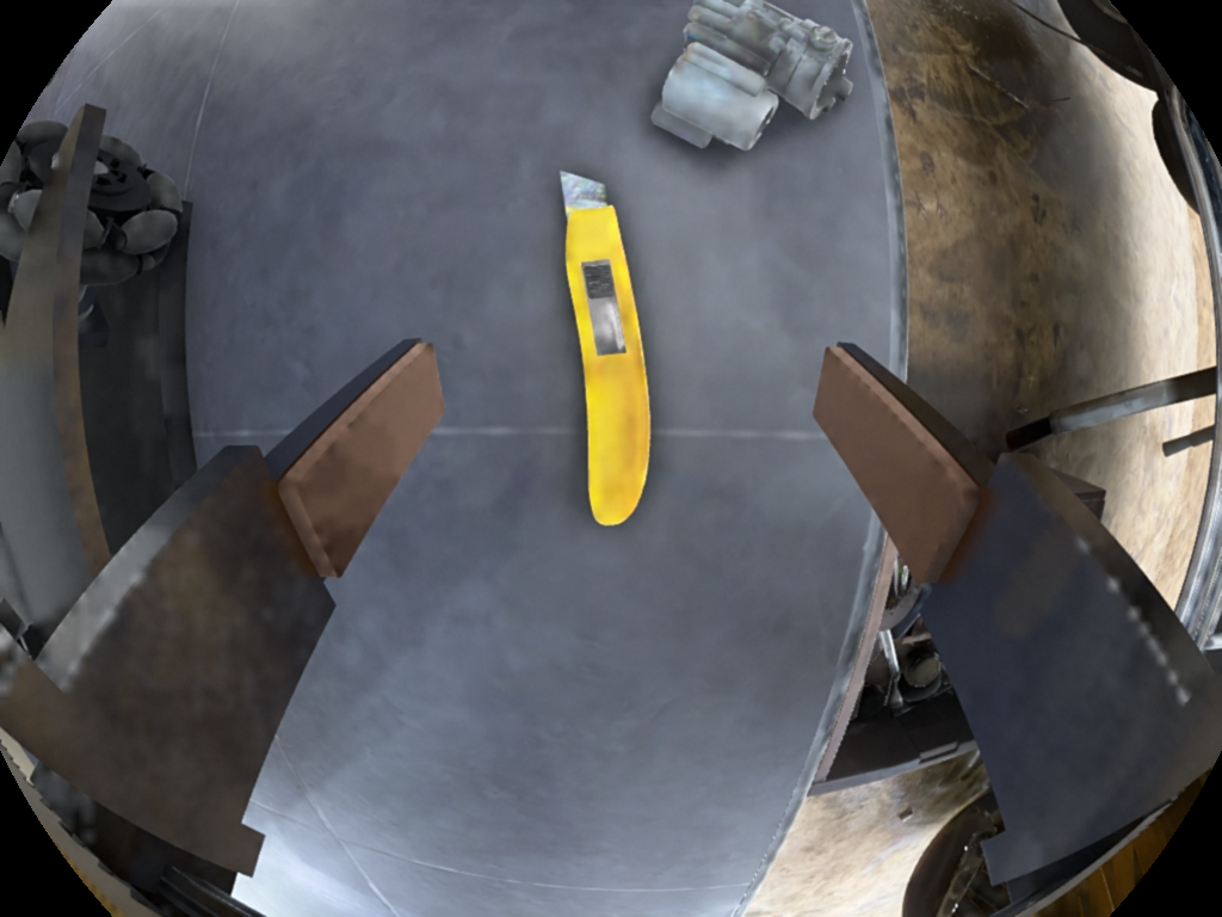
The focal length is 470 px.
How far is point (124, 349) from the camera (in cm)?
17.5
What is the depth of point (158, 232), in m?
0.128
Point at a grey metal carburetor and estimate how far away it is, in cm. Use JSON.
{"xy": [726, 55], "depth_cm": 13.0}
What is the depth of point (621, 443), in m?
0.185
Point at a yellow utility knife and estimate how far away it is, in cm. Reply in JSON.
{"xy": [597, 234], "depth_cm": 16.8}
